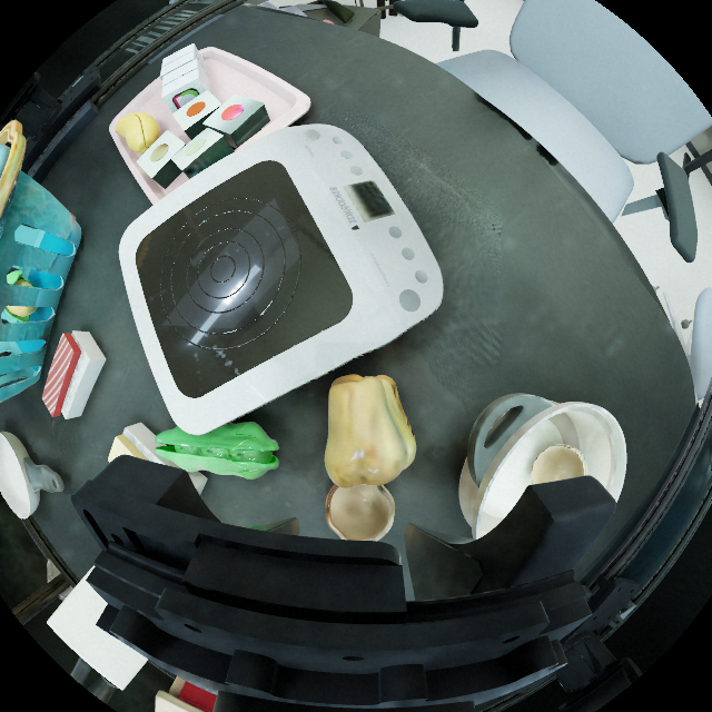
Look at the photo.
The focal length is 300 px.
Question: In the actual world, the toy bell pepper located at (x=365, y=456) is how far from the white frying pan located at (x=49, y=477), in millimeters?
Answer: 324 millimeters.

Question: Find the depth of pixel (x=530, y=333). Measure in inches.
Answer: 7.1 inches.

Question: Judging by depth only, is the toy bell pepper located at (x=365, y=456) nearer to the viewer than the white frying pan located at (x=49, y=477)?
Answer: Yes.

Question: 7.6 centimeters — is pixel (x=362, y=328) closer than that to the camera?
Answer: No.

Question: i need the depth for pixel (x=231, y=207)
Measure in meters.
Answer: 0.147 meters.

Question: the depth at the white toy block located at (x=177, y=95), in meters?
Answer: 0.147 meters.

